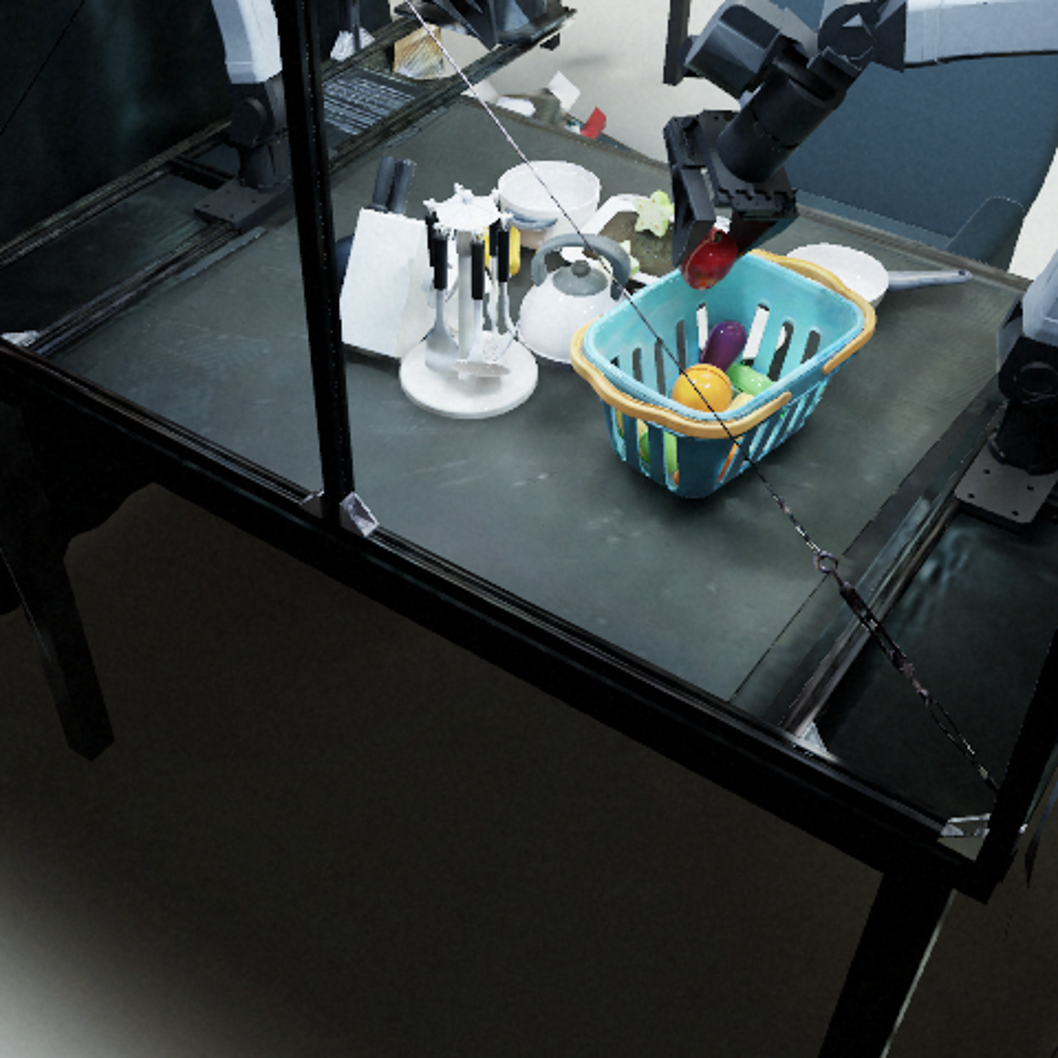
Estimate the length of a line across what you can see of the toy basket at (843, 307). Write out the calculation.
Physical size ≈ 25.9 cm
Edges: (608, 432), (848, 286)
Apparent size = √((848 − 608)² + (432 − 286)²) = 281 px
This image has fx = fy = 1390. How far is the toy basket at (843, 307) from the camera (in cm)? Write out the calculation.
Distance = focal length × physical size / apparent size = 1390 × 25.9 / 281 = 128.1 cm
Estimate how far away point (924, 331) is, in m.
1.47
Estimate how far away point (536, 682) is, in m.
1.24
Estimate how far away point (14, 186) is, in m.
1.63
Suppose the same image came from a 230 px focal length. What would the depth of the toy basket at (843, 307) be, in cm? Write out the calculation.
Distance = focal length × physical size / apparent size = 230 × 25.9 / 281 = 21.2 cm
